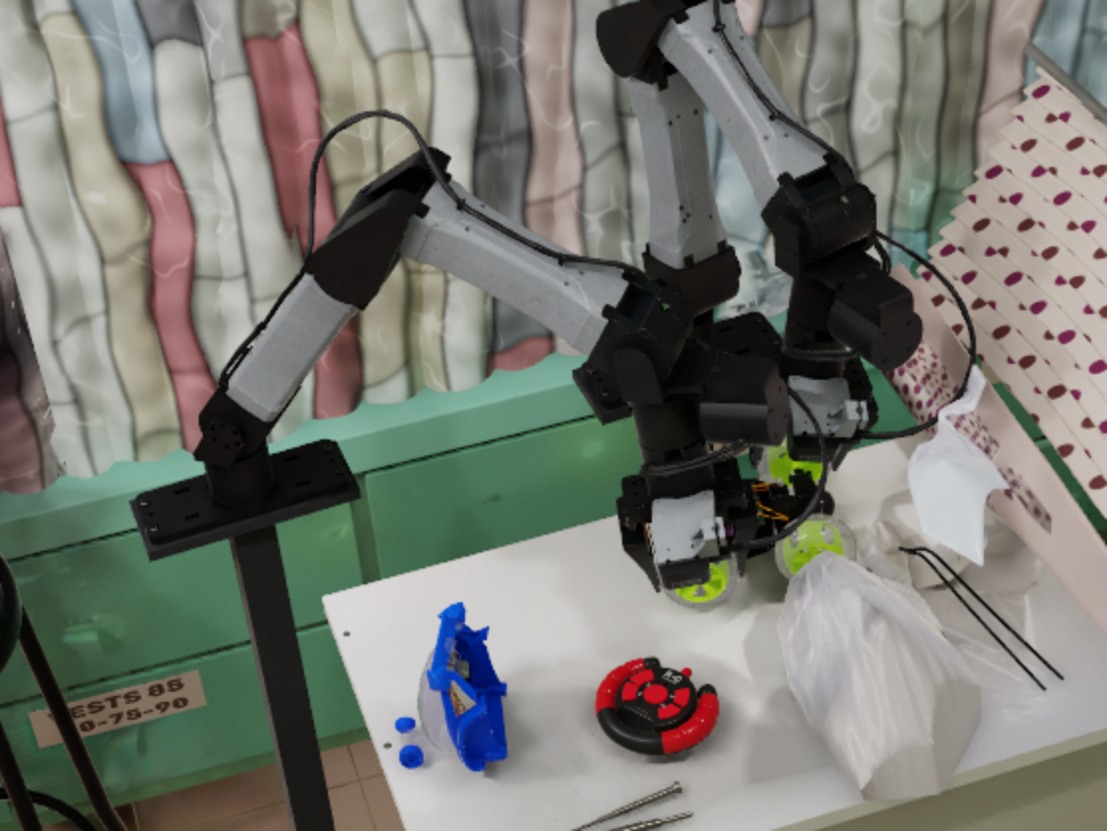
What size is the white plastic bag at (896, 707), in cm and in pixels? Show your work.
Actual size ≈ 22.3 cm
Opposite edges: (812, 558), (943, 788)
Apparent size = √((943 - 812)² + (788 - 558)²) = 265 px
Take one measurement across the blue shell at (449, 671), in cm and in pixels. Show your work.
Actual size ≈ 12.5 cm
Opposite edges: (448, 606), (452, 751)
Apparent size = √((452 - 448)² + (751 - 606)²) = 145 px
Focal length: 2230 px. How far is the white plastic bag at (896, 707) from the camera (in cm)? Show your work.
Depth = focal length · actual size / apparent size = 2230 · 22.3 / 265 = 187.7 cm
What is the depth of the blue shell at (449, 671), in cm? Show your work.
Depth = focal length · actual size / apparent size = 2230 · 12.5 / 145 = 192.2 cm
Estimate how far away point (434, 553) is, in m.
2.996
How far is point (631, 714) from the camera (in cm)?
185.1
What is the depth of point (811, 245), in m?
1.870
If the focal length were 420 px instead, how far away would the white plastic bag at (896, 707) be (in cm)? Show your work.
Depth = focal length · actual size / apparent size = 420 · 22.3 / 265 = 35.3 cm
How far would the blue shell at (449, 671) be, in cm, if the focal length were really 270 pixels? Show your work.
Depth = focal length · actual size / apparent size = 270 · 12.5 / 145 = 23.3 cm
